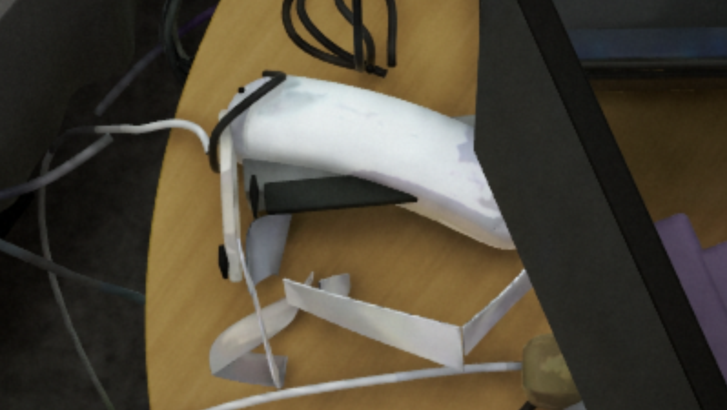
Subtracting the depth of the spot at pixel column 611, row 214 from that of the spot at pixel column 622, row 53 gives 0.3 meters.
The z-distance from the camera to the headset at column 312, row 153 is 1.7 meters.
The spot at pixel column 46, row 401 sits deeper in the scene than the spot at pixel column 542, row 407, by 0.8 meters.
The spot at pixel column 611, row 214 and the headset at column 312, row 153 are 0.5 meters apart.
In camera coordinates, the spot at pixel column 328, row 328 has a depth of 1.8 meters.
